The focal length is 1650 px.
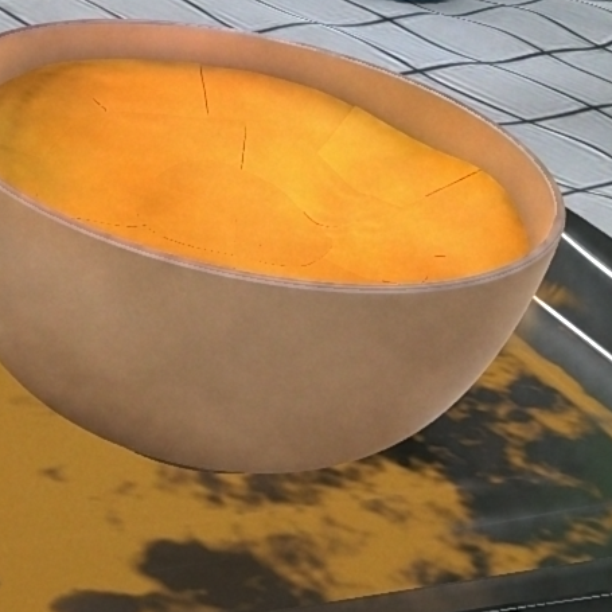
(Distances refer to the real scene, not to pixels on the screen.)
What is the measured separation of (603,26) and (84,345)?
0.452 metres

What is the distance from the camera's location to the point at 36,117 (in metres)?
0.315

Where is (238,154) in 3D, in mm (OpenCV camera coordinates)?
(-13, -30, 327)

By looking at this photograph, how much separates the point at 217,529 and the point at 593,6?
0.459 m

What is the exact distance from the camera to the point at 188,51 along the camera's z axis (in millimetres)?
348

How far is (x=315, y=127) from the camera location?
0.343 meters

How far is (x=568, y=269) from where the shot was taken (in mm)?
401

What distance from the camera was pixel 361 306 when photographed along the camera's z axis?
0.254m

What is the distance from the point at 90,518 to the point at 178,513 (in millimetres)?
16

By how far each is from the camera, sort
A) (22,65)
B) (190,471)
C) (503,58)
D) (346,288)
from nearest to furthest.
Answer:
(346,288) < (190,471) < (22,65) < (503,58)

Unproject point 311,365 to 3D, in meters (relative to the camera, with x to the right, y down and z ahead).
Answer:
(0.001, 0.009, 0.259)

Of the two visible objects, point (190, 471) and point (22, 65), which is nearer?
point (190, 471)

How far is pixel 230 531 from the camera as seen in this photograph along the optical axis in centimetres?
28.5

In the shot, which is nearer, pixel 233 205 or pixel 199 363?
pixel 199 363

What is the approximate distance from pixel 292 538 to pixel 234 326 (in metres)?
0.051

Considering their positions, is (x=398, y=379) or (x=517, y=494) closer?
(x=398, y=379)

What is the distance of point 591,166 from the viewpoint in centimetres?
51.3

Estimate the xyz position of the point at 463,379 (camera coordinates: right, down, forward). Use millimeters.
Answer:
(27, 13, 284)

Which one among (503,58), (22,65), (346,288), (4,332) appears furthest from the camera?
(503,58)

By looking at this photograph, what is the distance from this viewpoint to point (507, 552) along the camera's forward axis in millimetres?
299

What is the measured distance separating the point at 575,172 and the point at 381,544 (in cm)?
23.9

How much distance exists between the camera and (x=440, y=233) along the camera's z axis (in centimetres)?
31.6

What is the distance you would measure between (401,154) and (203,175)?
0.156ft
